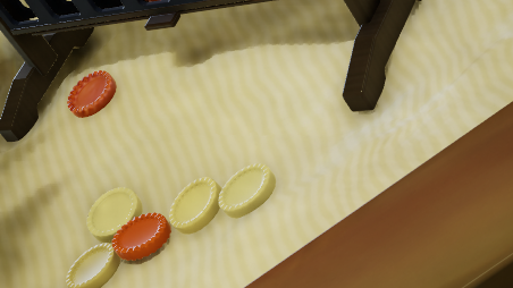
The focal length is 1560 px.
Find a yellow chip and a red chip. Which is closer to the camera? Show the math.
Yellow chip: at (78, 274), depth ≈ 83.3 cm
Red chip: at (78, 102), depth ≈ 92.8 cm
Compare the depths: 83.3 < 92.8
Answer: yellow chip
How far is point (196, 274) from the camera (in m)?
0.780
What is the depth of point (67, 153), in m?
0.909
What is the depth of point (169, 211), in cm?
84.1
